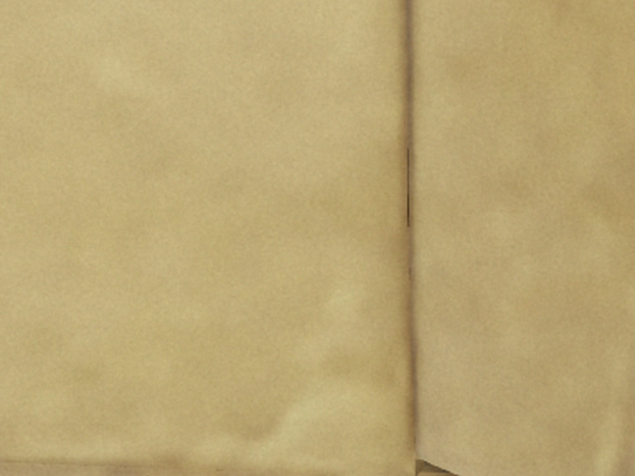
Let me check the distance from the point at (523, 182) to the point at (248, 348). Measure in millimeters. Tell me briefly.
That's roughly 29 mm.

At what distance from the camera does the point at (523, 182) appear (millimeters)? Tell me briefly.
About 99 mm.

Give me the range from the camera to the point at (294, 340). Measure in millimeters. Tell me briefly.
Roughly 121 mm.

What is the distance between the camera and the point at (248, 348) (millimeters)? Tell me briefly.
I'd estimate 122 mm.

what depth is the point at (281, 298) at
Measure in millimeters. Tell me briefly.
It's about 119 mm away.

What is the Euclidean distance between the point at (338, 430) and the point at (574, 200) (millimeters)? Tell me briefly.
Estimated: 36 mm.

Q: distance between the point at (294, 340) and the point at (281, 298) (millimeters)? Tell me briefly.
About 3 mm.

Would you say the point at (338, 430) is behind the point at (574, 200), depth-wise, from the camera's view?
Yes

